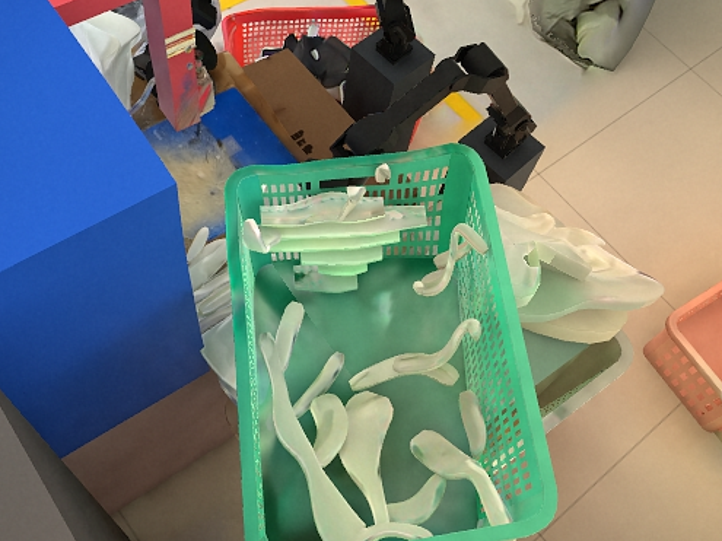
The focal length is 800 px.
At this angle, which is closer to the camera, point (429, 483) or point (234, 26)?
point (429, 483)

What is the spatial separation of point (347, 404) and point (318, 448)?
0.297ft

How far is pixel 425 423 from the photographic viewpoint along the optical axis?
1304 millimetres

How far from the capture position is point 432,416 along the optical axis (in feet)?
4.298

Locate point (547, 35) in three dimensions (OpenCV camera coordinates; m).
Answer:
(0.670, -0.842, 2.868)

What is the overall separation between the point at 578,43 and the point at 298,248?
76.21 inches

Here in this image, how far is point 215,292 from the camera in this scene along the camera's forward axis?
1495 millimetres

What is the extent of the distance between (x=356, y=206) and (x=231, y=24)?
1.391 metres

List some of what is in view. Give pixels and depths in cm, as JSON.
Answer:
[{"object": "green plastic basket", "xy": [328, 366], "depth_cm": 128.4}]

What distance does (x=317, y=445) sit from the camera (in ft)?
3.948

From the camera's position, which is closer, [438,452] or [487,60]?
[438,452]

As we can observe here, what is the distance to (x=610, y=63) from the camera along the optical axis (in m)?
2.812

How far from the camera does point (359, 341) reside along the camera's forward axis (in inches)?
53.52

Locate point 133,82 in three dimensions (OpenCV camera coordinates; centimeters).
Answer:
(-49.0, -40.5, 172.2)

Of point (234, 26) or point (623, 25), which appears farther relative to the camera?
point (623, 25)

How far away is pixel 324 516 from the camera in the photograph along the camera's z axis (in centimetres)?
114.0

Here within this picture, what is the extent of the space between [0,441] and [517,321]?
0.669 metres

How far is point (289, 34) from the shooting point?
248.3cm
